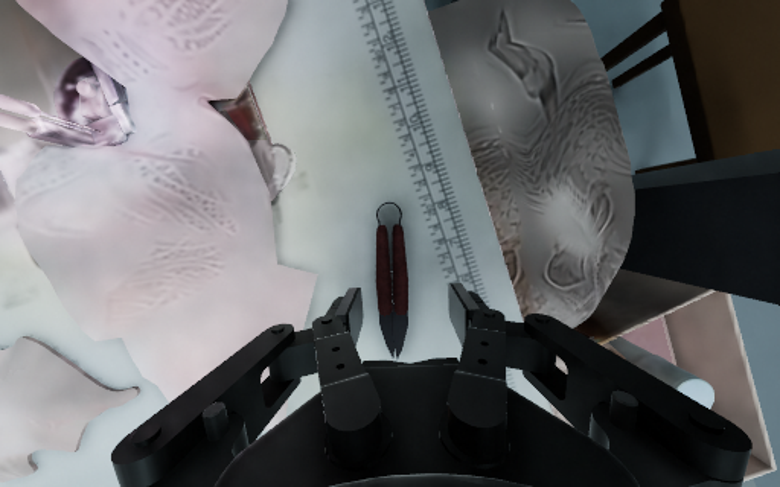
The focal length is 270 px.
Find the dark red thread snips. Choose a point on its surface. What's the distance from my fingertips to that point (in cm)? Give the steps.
Where the fingertips would meet: at (405, 304), depth ≈ 15.3 cm
Dark red thread snips: at (398, 320), depth ≈ 17.4 cm
Forward = object depth - fingertip depth = 17.4 - 15.3 = 2.1 cm
Right of the fingertips ≈ -0.3 cm
Down from the fingertips ≈ 1.6 cm
Straight-line distance = sqrt(forward^2 + right^2 + down^2) = sqrt(2.1^2 + (-0.3)^2 + 1.6^2) = 2.7 cm
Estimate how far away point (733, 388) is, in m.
0.50
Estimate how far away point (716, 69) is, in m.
0.45
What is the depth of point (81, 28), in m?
0.14
